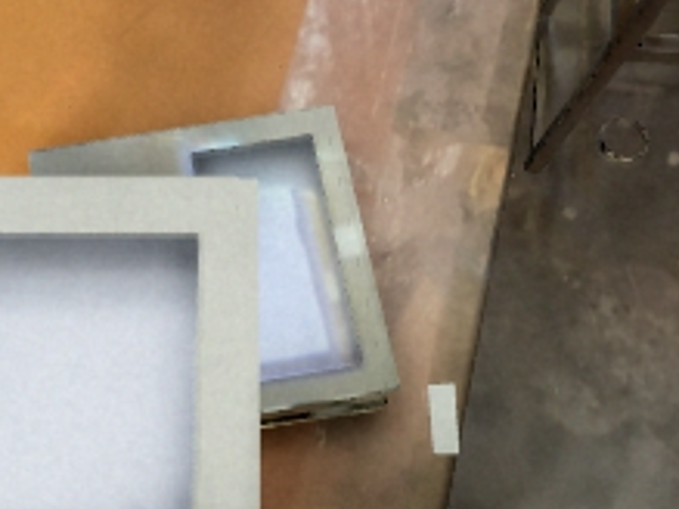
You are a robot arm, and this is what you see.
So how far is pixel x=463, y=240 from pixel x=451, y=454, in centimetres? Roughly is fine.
10
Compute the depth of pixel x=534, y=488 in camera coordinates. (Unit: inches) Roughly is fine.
49
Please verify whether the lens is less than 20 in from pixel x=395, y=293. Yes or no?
yes
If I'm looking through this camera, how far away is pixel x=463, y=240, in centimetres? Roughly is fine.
35
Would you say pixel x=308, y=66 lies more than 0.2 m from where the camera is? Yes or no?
yes
